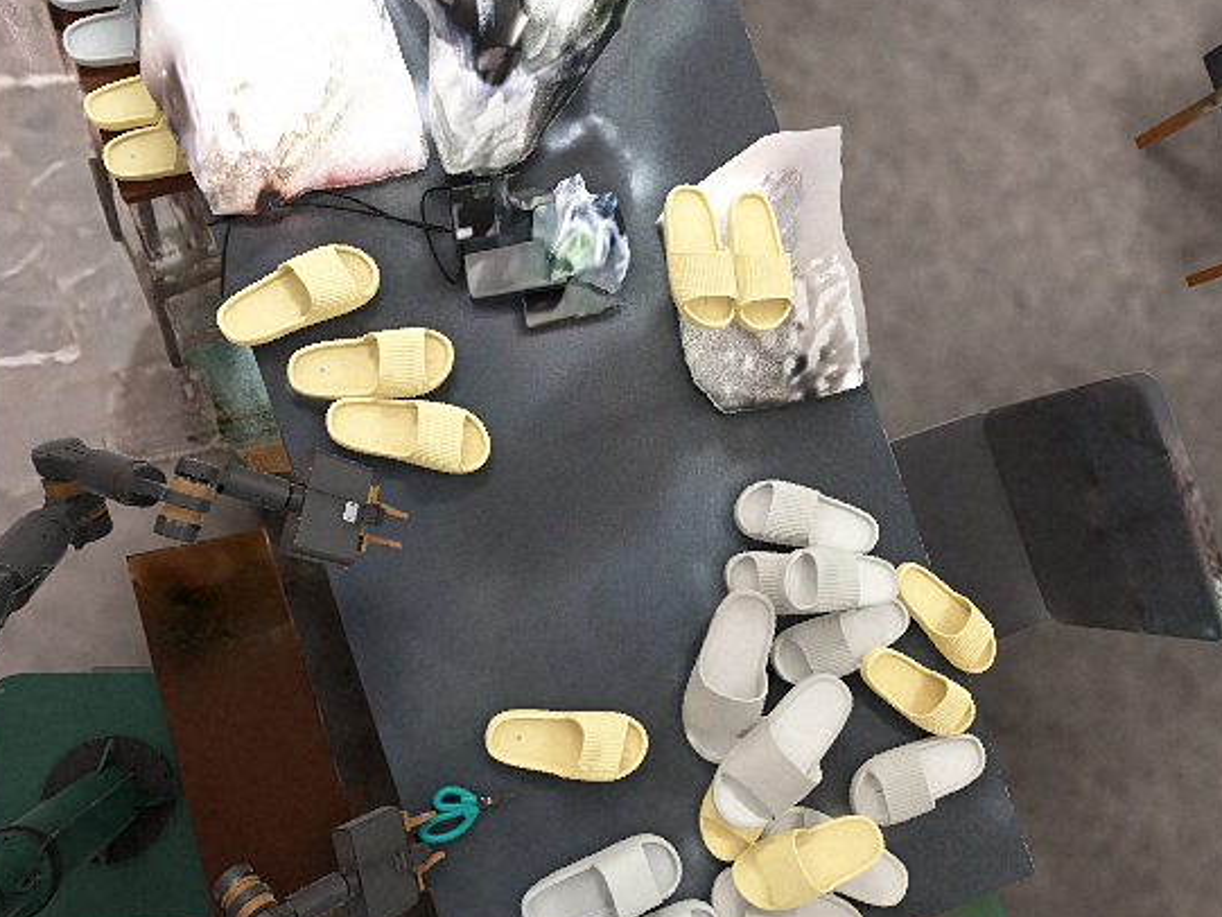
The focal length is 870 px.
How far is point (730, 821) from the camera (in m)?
1.325
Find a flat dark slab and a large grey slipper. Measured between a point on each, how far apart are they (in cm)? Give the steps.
Flat dark slab: at (599, 299), depth ≈ 144.5 cm
Large grey slipper: at (793, 757), depth ≈ 137.3 cm
Offset in the image plane ≈ 80.2 cm
Depth offset = 144.5 − 137.3 = 7.2 cm
Total distance = √(offset in the image plane² + depth offset²) = √(80.2² + 7.2²) = 80.5 cm
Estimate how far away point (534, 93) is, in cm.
138.3
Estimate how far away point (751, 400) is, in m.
1.476
